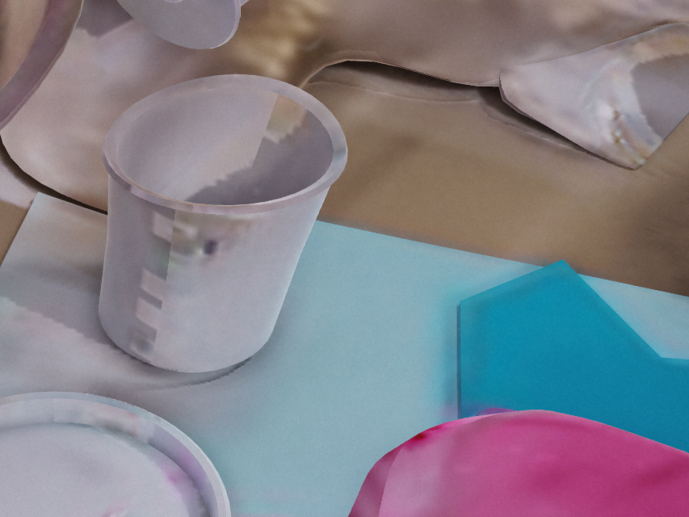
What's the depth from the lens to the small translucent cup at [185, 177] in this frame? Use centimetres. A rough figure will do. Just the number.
61
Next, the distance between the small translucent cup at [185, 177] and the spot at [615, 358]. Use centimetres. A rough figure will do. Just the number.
10
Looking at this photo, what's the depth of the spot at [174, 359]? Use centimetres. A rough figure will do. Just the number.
59
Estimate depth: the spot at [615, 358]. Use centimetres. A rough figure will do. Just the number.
61
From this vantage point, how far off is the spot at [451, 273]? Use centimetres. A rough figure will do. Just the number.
63
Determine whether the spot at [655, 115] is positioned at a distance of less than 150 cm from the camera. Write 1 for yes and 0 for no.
1
